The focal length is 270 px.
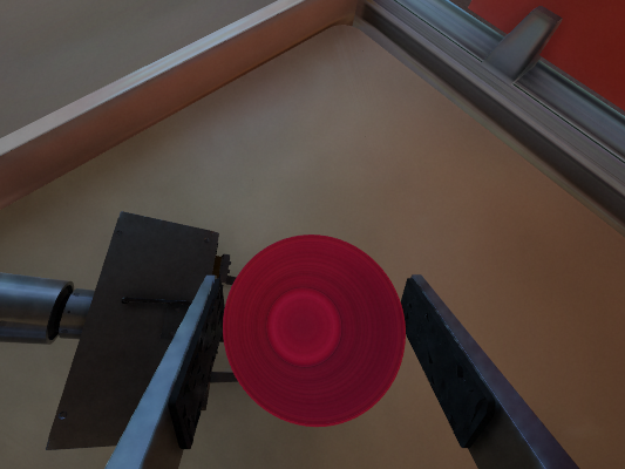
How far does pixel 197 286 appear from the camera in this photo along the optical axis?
22.7 centimetres

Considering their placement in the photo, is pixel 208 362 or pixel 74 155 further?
pixel 74 155

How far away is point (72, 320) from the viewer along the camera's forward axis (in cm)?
18.1

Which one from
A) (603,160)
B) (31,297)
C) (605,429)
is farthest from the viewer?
(603,160)

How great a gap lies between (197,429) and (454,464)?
0.270 metres

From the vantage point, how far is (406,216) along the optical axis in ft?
1.290

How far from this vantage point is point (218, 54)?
408 millimetres

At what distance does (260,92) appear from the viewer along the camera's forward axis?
45.0cm

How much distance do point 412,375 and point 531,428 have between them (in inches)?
11.37

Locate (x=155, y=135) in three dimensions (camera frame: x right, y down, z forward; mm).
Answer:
(-246, -154, 404)

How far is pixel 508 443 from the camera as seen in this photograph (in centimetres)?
6.9

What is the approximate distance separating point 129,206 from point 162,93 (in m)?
0.178

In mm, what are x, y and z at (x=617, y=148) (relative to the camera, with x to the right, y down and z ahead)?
(397, -114, 403)

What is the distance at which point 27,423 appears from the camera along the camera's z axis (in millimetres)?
266

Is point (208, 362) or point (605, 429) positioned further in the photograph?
point (605, 429)

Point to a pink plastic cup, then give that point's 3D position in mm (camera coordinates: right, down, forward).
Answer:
[282,311], at (-23, 54, 191)

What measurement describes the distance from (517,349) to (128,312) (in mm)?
412

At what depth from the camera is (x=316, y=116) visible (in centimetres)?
44.1
